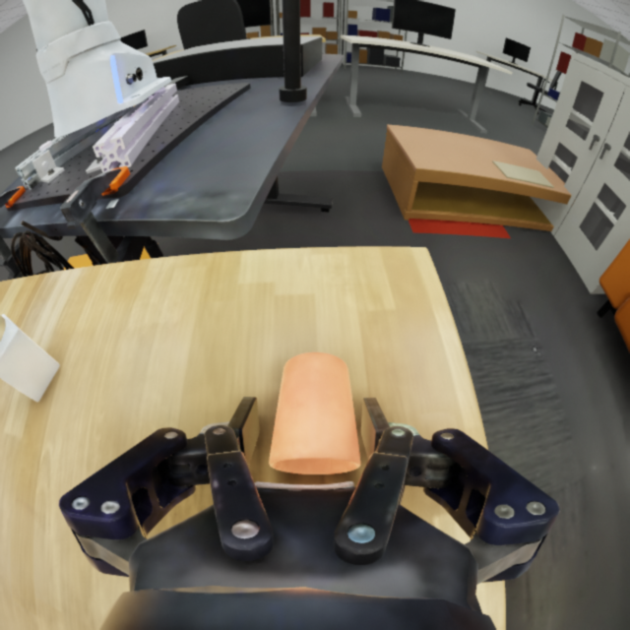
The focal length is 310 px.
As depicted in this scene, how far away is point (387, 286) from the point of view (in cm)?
21.1

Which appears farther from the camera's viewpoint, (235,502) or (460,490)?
(460,490)

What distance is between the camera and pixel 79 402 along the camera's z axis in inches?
6.17

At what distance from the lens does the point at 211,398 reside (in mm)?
164

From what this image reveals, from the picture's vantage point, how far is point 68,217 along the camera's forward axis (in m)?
0.21

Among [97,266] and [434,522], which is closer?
[434,522]

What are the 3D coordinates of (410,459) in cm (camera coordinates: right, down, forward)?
(3.5, 5.3, 10.1)

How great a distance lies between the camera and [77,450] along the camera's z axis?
5.44 inches

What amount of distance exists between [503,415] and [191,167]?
1081 millimetres

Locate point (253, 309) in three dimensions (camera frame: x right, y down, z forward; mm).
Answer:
(-41, -4, 200)

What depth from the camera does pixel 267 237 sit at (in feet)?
4.39

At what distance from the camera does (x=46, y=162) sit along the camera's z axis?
0.998 feet

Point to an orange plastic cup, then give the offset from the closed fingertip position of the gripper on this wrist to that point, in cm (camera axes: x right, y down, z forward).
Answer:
(303, 414), offset (-0.2, -1.0, -3.5)

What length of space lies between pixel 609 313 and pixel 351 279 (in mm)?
1786

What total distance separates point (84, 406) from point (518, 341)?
129.1 cm

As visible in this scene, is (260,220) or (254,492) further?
(260,220)

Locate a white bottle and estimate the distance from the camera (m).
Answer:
(20,364), 0.133 m

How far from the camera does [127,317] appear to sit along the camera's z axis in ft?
0.64

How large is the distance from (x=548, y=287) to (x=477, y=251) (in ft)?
1.36
